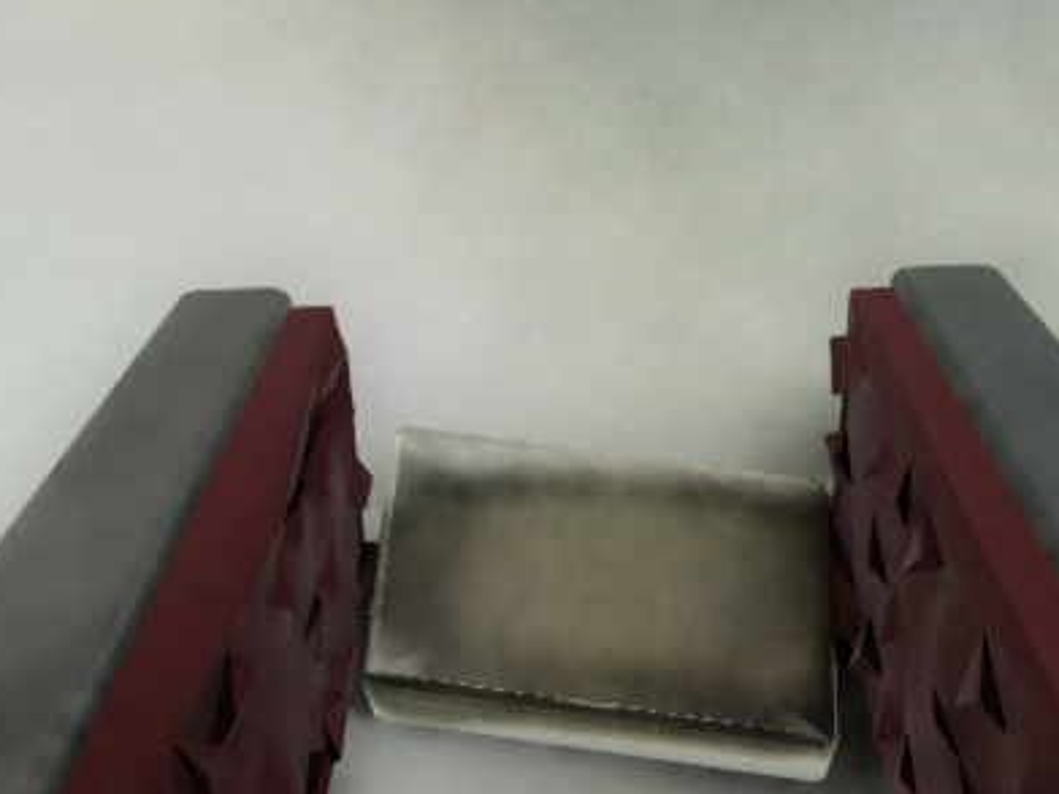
Could you tell me the width of the small grey block in centimeters? 1.5 cm.
Sanity check: how long is the small grey block really in centimeters? 2.3 cm.
Tell me the distance from the viewpoint to the small grey block. (in centimeters) 7.0 cm.
